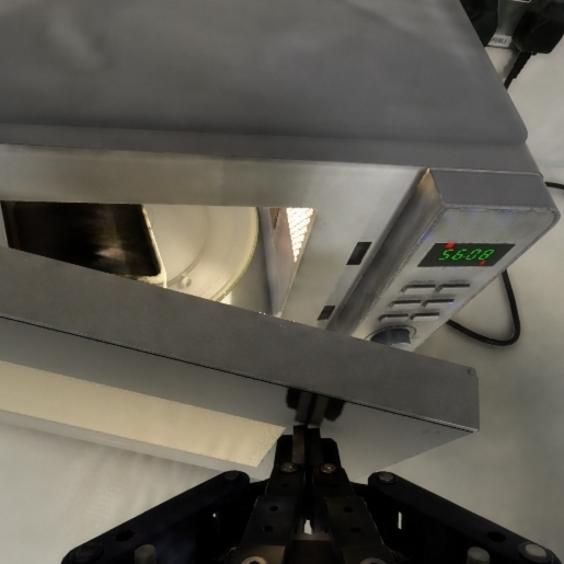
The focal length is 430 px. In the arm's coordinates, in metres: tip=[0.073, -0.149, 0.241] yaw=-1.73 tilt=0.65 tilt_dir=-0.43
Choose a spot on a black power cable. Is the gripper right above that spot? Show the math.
Black power cable: at (457, 326)
Spot straight below the gripper: (256, 491)
Offset right in the picture ≈ 0.221 m
Offset up in the picture ≈ 0.176 m
Picture right, in the arm's axes = (cos(yaw), sin(yaw)) = (cos(-1.73), sin(-1.73)) = (-0.159, -0.987)
Picture up, in the arm's axes = (-sin(yaw), cos(yaw)) = (0.987, -0.159)
Move = offset right × picture right + offset up × picture up = 0.221 × (-0.159, -0.987) + 0.176 × (0.987, -0.159) = (0.139, -0.246) m
Target = tip + move = (0.073, -0.149) + (0.139, -0.246) = (0.212, -0.395) m
Length of the move = √(0.139² + (-0.246)²) = 0.283 m
Lined up (within 0.02 m)? 0.283 ≥ 0.02, so no
